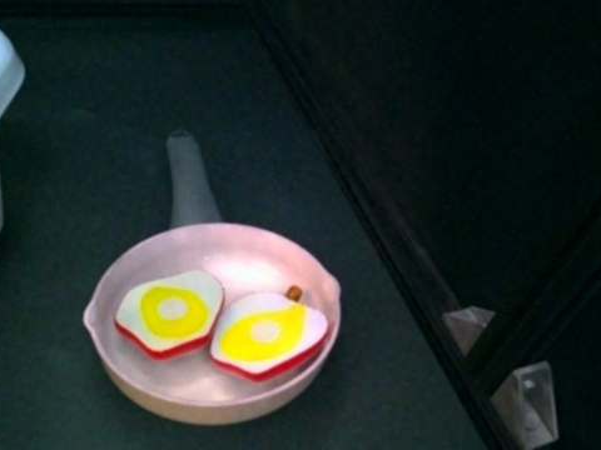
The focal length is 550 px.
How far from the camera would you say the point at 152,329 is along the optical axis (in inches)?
9.99

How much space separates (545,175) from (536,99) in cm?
3.4

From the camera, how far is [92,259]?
0.31 meters

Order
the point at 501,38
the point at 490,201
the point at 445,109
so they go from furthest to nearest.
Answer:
1. the point at 445,109
2. the point at 490,201
3. the point at 501,38

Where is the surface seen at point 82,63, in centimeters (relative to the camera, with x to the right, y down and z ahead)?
(-17.6, -13.0, 44.5)

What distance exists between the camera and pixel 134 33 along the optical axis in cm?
48.7

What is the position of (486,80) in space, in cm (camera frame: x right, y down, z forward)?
(9.1, -7.1, 26.6)

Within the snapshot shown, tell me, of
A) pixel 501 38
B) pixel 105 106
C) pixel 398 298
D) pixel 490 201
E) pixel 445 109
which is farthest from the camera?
pixel 105 106

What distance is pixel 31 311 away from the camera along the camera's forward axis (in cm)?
28.2

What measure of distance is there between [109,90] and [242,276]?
0.684 ft

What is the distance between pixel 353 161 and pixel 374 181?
0.03m

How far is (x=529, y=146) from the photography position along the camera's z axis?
24.6 cm

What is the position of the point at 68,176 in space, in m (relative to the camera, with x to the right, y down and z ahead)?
(-0.148, -0.031, 0.353)

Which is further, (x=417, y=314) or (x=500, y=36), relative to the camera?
(x=417, y=314)

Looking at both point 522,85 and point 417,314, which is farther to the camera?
point 417,314

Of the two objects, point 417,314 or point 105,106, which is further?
point 105,106

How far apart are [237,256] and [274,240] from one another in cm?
2.6

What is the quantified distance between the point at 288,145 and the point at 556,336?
237mm

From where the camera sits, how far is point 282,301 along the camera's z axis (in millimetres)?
280

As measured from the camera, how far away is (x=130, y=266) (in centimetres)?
28.4

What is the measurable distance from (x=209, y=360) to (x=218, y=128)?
0.20 metres

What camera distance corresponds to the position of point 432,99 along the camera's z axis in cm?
31.0

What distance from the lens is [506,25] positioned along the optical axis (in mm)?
248
